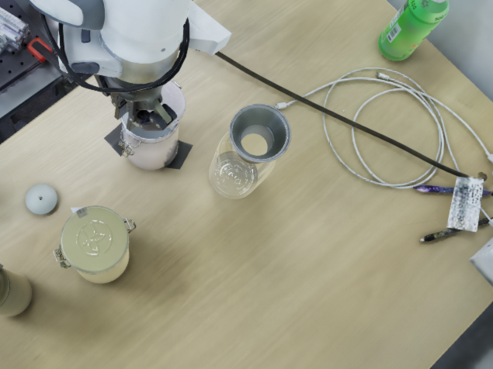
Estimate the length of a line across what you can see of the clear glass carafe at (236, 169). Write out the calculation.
True span ~ 8.2 cm
Edge pixels: (213, 157), (260, 183)
Span in pixels = sqrt((260 - 213)**2 + (183 - 157)**2) = 54 px
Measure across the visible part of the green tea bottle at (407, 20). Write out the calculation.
True span ~ 6.4 cm
Edge pixels: (396, 12), (426, 35)
Span in pixels = sqrt((426 - 396)**2 + (35 - 12)**2) = 38 px
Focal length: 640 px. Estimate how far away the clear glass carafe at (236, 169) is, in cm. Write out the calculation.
Depth = focal length * true span / span in pixels = 640 * 8.2 / 54 = 97.2 cm
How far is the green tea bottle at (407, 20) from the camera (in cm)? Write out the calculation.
Depth = focal length * true span / span in pixels = 640 * 6.4 / 38 = 107.8 cm
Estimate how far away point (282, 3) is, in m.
1.197
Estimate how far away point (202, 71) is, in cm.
114.2
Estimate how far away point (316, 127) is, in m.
1.127
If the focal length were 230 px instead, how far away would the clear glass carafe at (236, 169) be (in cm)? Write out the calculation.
Depth = focal length * true span / span in pixels = 230 * 8.2 / 54 = 34.9 cm
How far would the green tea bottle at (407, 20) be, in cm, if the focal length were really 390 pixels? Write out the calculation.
Depth = focal length * true span / span in pixels = 390 * 6.4 / 38 = 65.7 cm
